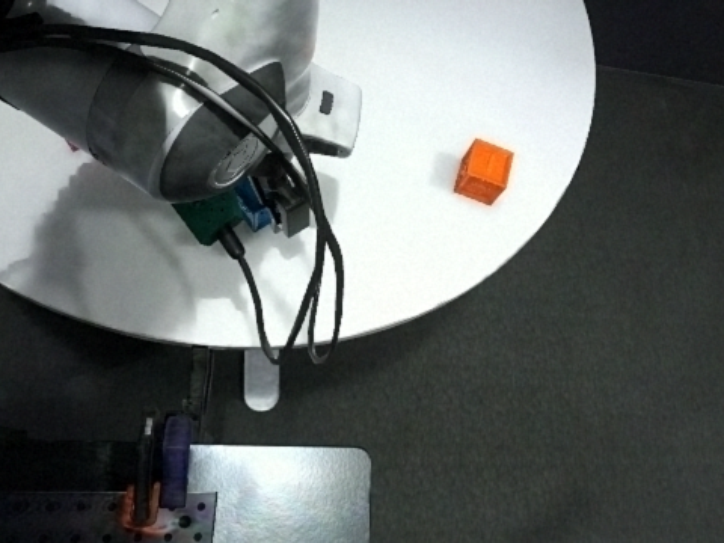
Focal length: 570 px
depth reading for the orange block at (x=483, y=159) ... 0.70 m
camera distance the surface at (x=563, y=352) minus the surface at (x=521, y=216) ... 0.76 m
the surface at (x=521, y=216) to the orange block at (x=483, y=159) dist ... 0.10 m
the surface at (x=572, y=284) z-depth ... 1.57 m
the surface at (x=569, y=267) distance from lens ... 1.59 m
